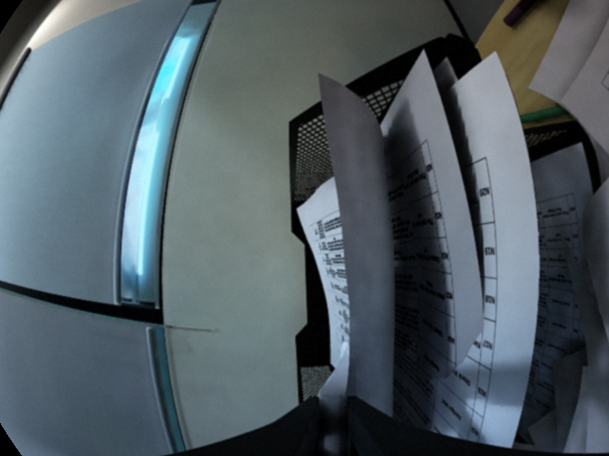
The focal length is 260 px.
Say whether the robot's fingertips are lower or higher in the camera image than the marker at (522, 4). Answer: The robot's fingertips are lower in the camera image.
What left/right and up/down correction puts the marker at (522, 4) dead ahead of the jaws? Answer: You'd go 168 mm to the right and 258 mm up.
